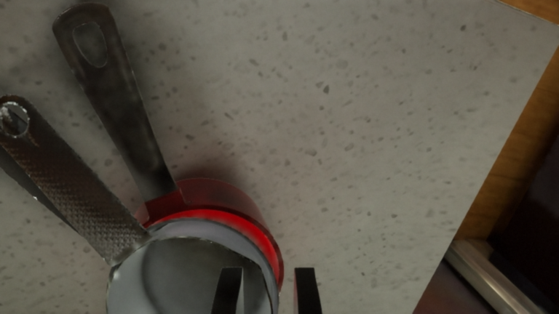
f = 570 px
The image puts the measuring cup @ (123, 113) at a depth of 0.19 metres.
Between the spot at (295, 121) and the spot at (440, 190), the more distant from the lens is the spot at (440, 190).
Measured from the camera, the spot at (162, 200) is 0.20 metres away.
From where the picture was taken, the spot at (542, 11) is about 1.43 metres away.
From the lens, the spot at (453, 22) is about 0.24 metres away.
